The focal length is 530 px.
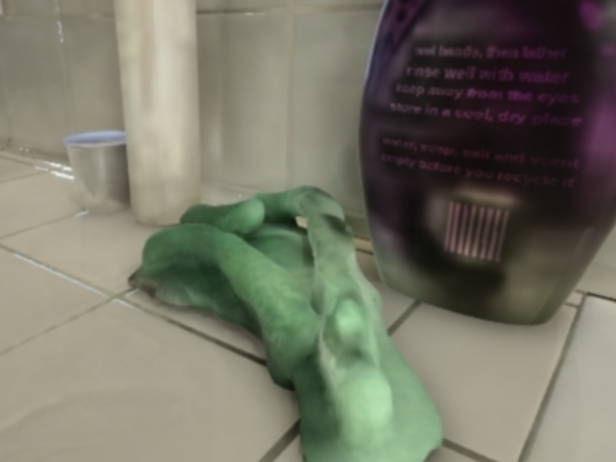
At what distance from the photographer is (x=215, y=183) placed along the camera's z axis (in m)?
0.366

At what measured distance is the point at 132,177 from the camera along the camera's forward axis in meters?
0.305

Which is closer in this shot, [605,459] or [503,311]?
[605,459]

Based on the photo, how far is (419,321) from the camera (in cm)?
22.0

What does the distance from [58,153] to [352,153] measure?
0.298m

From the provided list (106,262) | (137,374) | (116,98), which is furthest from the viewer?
(116,98)

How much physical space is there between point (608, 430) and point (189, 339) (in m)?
0.139

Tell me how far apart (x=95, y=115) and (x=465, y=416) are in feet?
1.198

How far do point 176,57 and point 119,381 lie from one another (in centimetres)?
17.9

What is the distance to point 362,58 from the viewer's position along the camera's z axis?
282 mm

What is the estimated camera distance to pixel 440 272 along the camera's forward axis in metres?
0.221

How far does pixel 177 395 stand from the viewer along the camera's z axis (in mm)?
169

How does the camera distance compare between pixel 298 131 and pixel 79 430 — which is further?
pixel 298 131

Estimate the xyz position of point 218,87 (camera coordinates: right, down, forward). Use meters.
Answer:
(-0.059, -0.093, 0.338)

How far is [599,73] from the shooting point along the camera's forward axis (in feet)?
0.577

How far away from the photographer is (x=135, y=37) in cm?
27.0

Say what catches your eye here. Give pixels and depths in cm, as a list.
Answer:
- green cloth (199,265): 22.7 cm
- purple soap bottle (520,166): 19.3 cm

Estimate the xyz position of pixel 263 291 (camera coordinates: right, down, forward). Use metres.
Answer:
(-0.016, 0.021, 0.185)
